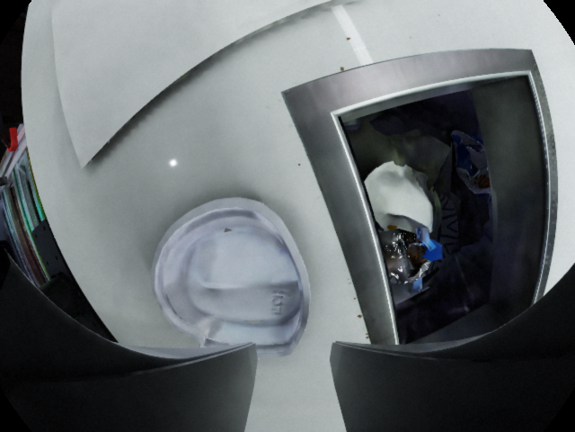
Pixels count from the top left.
(1) Has the white lid near (261,265) got more than 7 cm of space between it and the camera?
Solution: Yes.
(2) Has point (314,74) got more than 4 cm of space between it and the camera?
Solution: Yes.
(3) Has point (305,362) got more than 19 cm of space between it and the camera?
Solution: No.
(4) Has the white sheet near (254,15) got more than 20 cm of space between it and the camera?
Solution: No.
(5) Has point (307,422) got more than 30 cm of space between it and the camera?
Solution: No.
(6) Has point (188,85) got more than 4.9 cm of space between it and the camera?
Solution: Yes.
(7) Please tell me the depth of point (438,68) as seen from the camera. Give it in centimeters.
Solution: Looks like 7.9 cm.
(8) What's the z-distance of point (92,110) from the camera (centimeters)?
Solution: Point (92,110) sits about 8.5 cm away.
